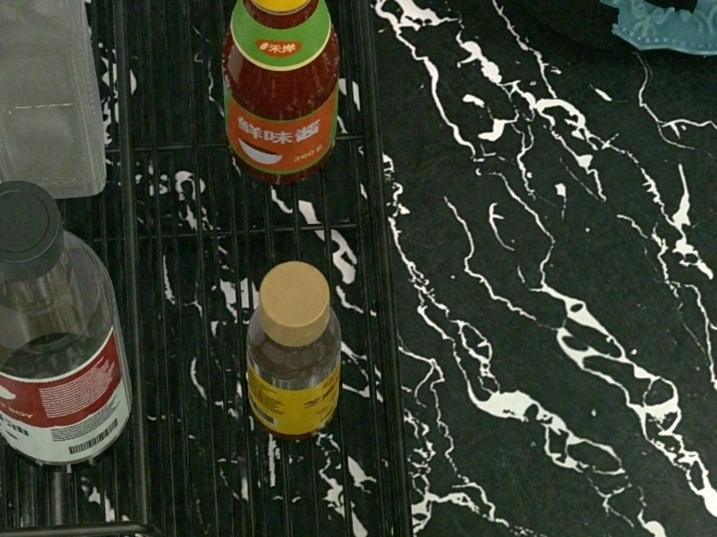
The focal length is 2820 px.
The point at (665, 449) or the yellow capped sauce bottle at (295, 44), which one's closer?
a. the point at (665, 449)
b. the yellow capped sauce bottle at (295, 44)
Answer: b.
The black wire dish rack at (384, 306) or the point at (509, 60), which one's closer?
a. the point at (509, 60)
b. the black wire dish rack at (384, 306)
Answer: b.
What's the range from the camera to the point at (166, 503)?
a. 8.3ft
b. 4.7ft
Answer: b.
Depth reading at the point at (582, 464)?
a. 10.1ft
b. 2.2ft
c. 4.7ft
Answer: c.
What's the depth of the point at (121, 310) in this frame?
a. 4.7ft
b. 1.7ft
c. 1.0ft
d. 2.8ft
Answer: a.
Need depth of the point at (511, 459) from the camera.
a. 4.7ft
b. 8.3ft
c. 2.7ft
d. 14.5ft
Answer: a.
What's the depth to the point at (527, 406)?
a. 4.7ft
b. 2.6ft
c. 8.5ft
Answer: a.
